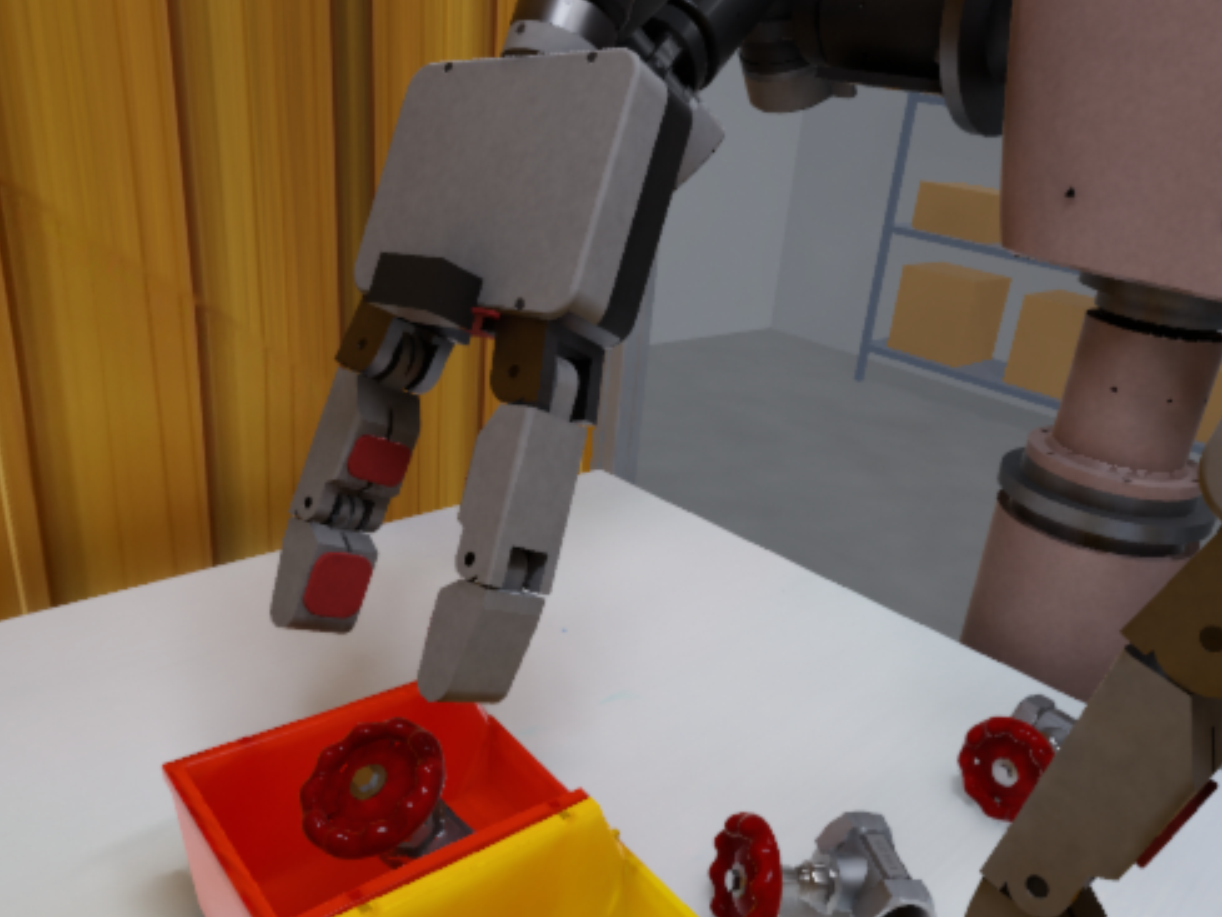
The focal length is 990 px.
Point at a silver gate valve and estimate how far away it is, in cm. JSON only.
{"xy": [905, 908], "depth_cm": 49.2}
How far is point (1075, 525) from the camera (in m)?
0.722
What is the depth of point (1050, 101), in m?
0.656
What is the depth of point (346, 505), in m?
0.462
